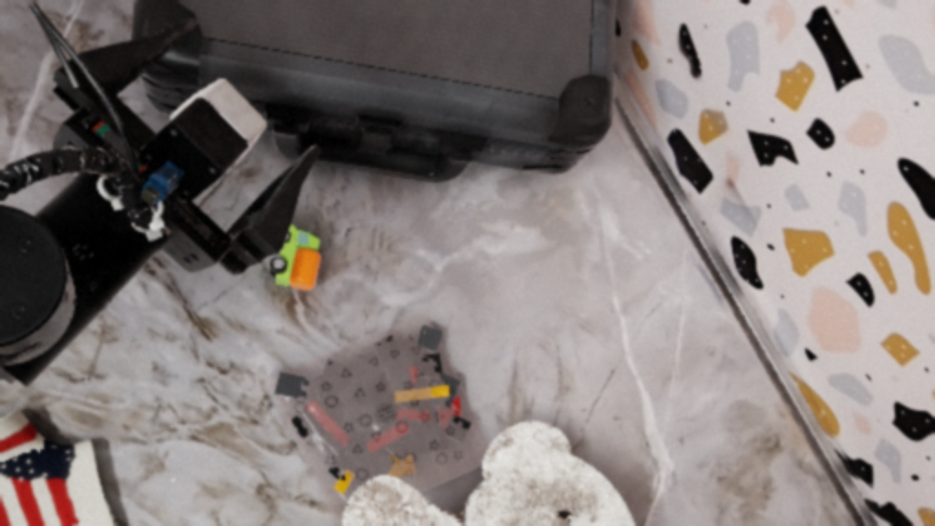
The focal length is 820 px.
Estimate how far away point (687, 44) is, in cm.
65.0
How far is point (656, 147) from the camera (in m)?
0.734
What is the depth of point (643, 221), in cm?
69.6
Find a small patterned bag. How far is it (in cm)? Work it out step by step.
Pixel: (331, 417)
Endpoints: (301, 452), (461, 386)
Size in the image = √((461 - 301)² + (452 - 386)²) = 173 px
Physical size ≈ 12.6 cm
Distance = focal length · physical size / size in the image = 820 · 12.6 / 173 = 59.7 cm
